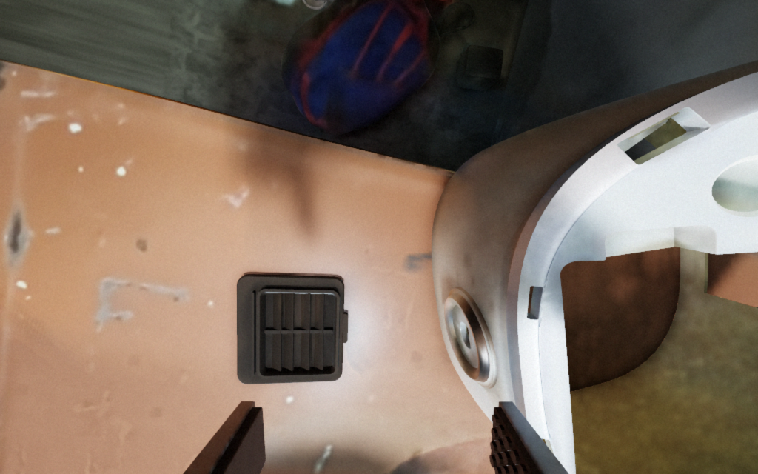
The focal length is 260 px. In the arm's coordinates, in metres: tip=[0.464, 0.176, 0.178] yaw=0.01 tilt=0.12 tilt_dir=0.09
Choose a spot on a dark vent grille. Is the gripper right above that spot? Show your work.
Dark vent grille: at (301, 318)
Going straight down, the gripper lands at: (362, 307)
Offset right in the picture ≈ -0.043 m
Offset up in the picture ≈ -0.006 m
Picture right, in the arm's axes = (cos(yaw), sin(yaw)) = (cos(0.01), sin(0.01)) = (1.000, 0.010)
Picture up, in the arm's axes = (-sin(yaw), cos(yaw)) = (-0.010, 1.000)
Move = offset right × picture right + offset up × picture up = -0.043 × (1.000, 0.010) + (-0.006) × (-0.010, 1.000) = (-0.043, -0.006) m
New position = tip + move = (0.464, 0.176) + (-0.043, -0.006) = (0.421, 0.170) m
Distance to move = √((-0.043)² + (-0.006)²) = 0.043 m
Lined up (within 0.02 m)? 0.043 ≥ 0.02, so no
